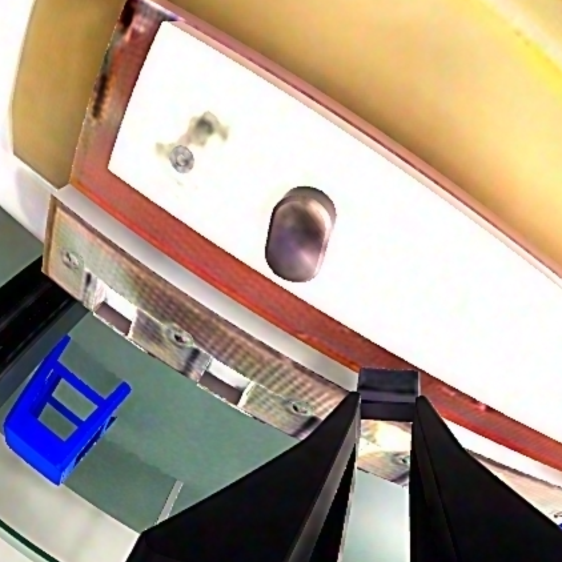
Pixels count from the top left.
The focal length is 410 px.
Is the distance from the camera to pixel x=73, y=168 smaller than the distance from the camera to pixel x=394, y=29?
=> nope
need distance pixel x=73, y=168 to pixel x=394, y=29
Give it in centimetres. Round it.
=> 10
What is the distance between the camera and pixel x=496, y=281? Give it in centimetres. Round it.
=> 9
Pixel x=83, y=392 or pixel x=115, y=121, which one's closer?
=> pixel x=115, y=121
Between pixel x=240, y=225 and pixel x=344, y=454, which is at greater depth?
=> pixel x=240, y=225
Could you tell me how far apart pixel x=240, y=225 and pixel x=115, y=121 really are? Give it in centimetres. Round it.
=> 5
